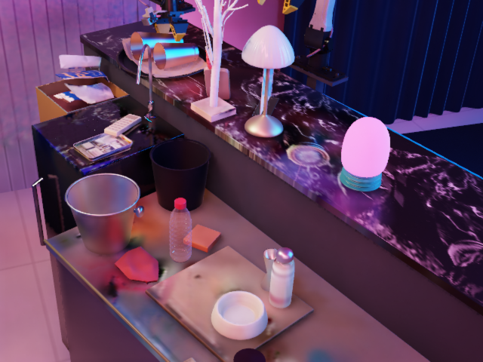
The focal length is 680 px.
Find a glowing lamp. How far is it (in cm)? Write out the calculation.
Location: (358, 140)
Endpoints: (359, 190), (371, 117)
Span in the image = sqrt((371 - 359)^2 + (190 - 117)^2) = 74 px
Physical span: about 19.0 cm
Distance = focal length * physical span / span in the image = 680 * 19.0 / 74 = 174.6 cm
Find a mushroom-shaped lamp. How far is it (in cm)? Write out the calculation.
Location: (272, 41)
Endpoints: (267, 25), (267, 138)
Span in the image = 138 - 25 = 113 px
Physical span: about 31.6 cm
Distance = focal length * physical span / span in the image = 680 * 31.6 / 113 = 190.2 cm
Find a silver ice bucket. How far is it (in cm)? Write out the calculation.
Location: (88, 204)
Endpoints: (93, 174), (125, 247)
Span in the image = sqrt((125 - 93)^2 + (247 - 174)^2) = 80 px
Physical span: about 22.1 cm
Distance = focal length * physical span / span in the image = 680 * 22.1 / 80 = 187.9 cm
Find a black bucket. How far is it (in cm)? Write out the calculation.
Location: (186, 176)
Endpoints: (153, 174), (206, 174)
Span in the image = 206 - 153 = 53 px
Physical span: about 15.5 cm
Distance = focal length * physical span / span in the image = 680 * 15.5 / 53 = 198.9 cm
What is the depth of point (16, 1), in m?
2.970
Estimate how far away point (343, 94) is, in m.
3.949
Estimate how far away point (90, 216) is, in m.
1.740
